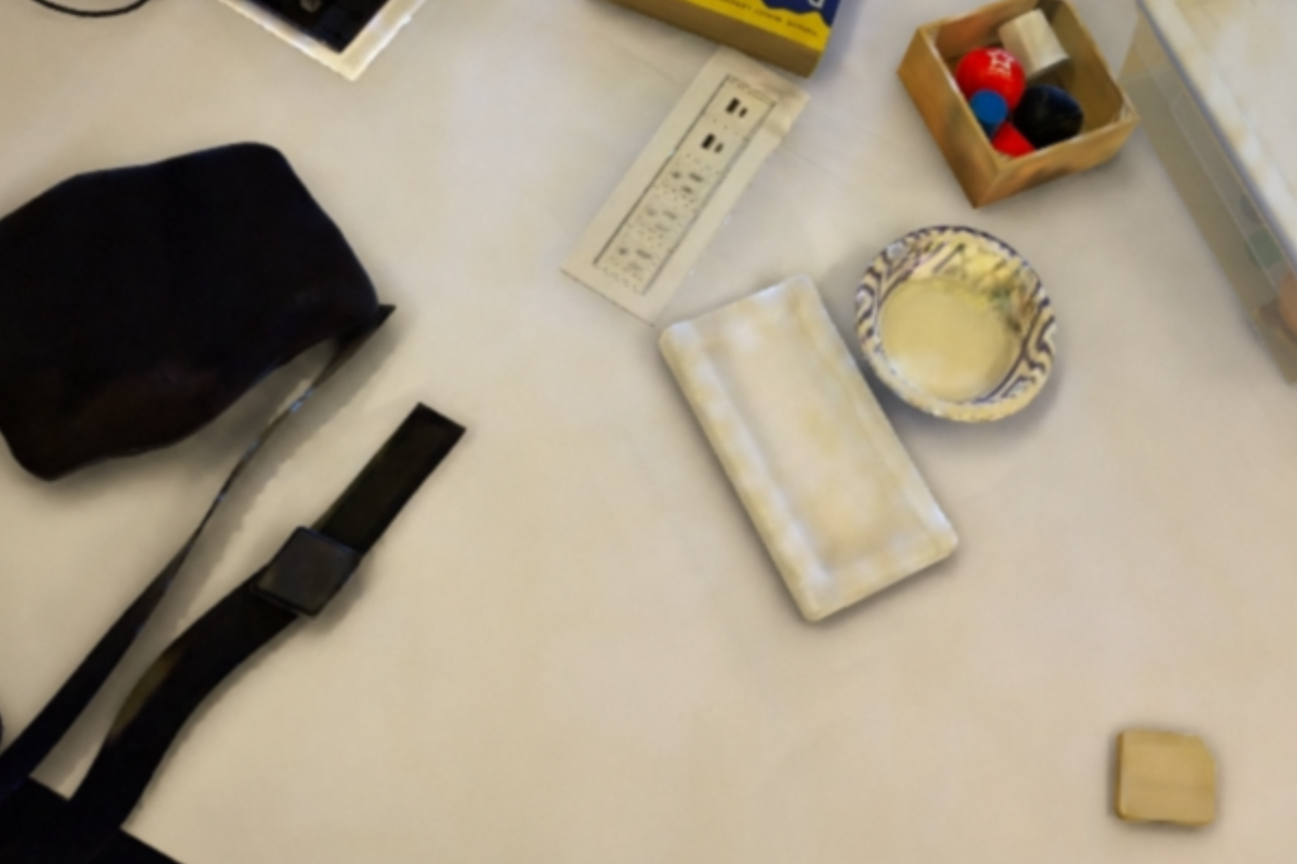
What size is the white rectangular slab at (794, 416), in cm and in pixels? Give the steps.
Real size ~ 22.6 cm
Edge pixels: (733, 302), (885, 586)
Size in the image = sqrt((885 - 733)**2 + (586 - 302)**2) = 322 px
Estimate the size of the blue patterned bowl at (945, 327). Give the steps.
Real size ~ 14.9 cm
Edge pixels: (855, 324), (1054, 324)
Size in the image = 1054 - 855 = 199 px
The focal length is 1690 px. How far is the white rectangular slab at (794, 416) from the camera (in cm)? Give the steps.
Distance = focal length * real size / size in the image = 1690 * 22.6 / 322 = 118.6 cm
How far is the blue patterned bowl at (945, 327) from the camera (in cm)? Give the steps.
Distance = focal length * real size / size in the image = 1690 * 14.9 / 199 = 126.5 cm
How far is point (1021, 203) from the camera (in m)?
1.31
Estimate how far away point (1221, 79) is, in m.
1.26
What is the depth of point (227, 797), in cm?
101.8
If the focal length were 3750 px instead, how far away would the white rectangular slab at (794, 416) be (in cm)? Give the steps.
Distance = focal length * real size / size in the image = 3750 * 22.6 / 322 = 263.2 cm
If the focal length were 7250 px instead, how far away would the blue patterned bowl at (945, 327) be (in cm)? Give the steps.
Distance = focal length * real size / size in the image = 7250 * 14.9 / 199 = 542.8 cm
